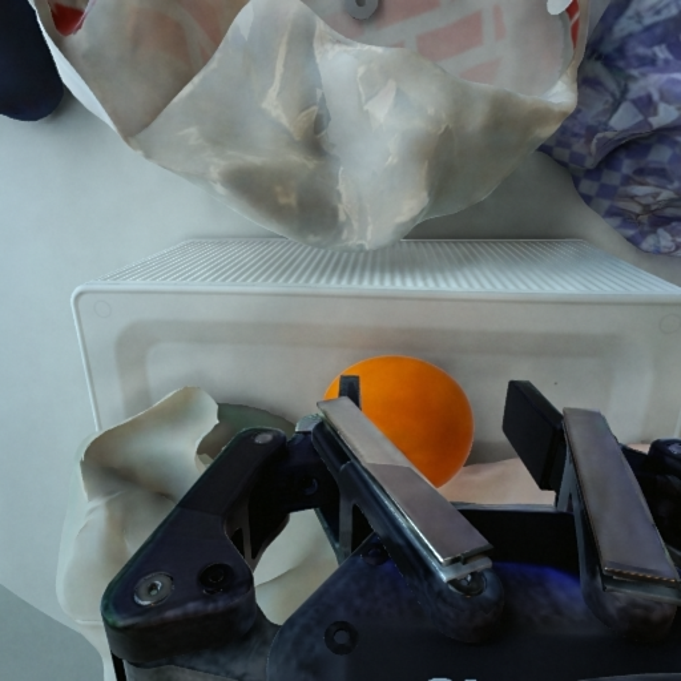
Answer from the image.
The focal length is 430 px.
Q: Distance from camera: which is greater, the washer seen at (369, 11) or pixel (350, 347)?
A: My answer is the washer seen at (369, 11).
Q: Could you estimate how much farther pixel (266, 507) is from the camera than pixel (544, 518) in mm?
A: Something like 24 mm.
Q: Work out how far pixel (230, 556) is from the camera's viewpoint. [mm]
A: Maybe 76 mm.
